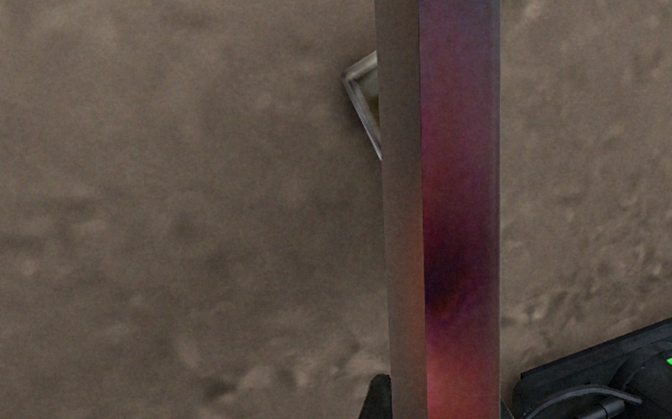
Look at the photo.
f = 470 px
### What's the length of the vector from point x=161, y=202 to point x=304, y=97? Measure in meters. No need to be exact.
0.07 m

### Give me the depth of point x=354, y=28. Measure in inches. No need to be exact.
8 in

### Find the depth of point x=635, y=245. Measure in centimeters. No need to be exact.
27 cm

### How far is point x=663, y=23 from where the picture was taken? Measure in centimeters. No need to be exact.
22 cm

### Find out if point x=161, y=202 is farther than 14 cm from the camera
Yes

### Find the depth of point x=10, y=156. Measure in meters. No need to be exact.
0.19 m

